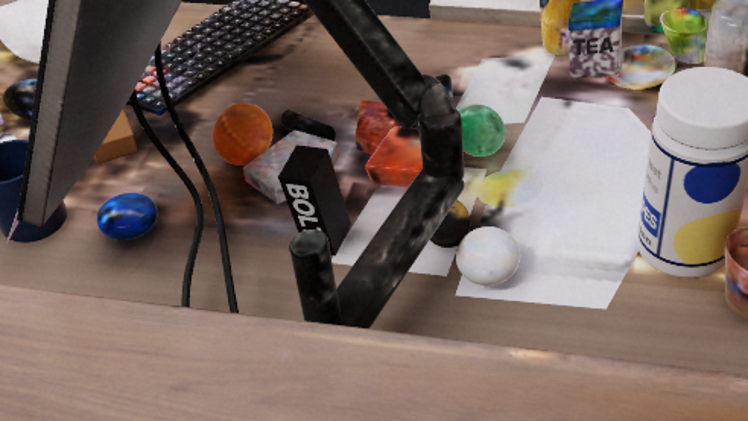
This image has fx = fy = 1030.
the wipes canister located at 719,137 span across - 0.3 feet
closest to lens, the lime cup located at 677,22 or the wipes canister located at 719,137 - the wipes canister
